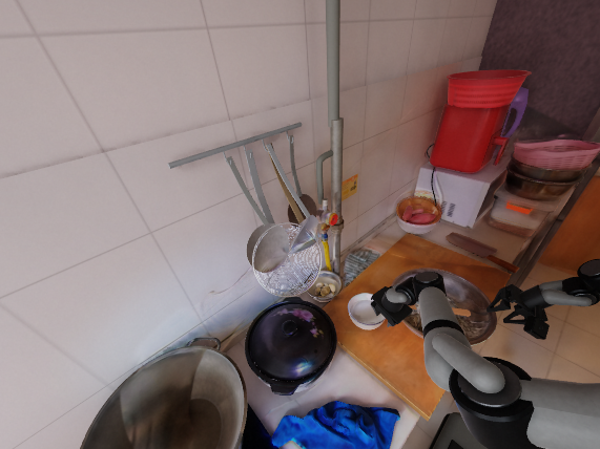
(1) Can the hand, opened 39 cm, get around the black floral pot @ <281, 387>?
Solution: Yes
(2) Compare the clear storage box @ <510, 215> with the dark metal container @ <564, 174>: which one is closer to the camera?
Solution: dark metal container
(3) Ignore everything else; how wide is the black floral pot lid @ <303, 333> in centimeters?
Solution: 24.9
